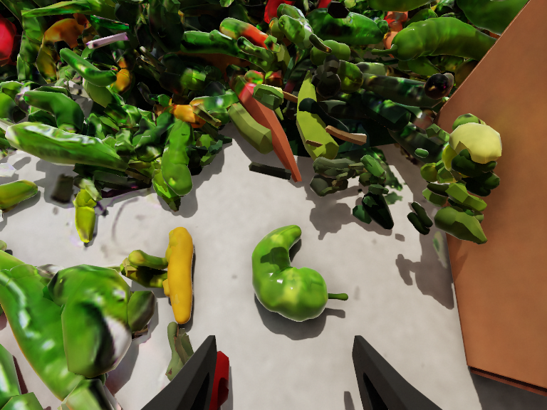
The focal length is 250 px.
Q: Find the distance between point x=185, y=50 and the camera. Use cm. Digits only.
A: 21.8
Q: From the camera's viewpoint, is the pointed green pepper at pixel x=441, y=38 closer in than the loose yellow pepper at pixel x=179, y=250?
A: No
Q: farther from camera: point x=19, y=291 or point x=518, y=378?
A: point x=19, y=291
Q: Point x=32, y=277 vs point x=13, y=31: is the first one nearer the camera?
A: Yes
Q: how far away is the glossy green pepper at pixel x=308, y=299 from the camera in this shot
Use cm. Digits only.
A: 14.6
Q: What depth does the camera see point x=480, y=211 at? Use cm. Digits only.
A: 13.9
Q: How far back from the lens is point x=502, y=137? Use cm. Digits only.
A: 14.4
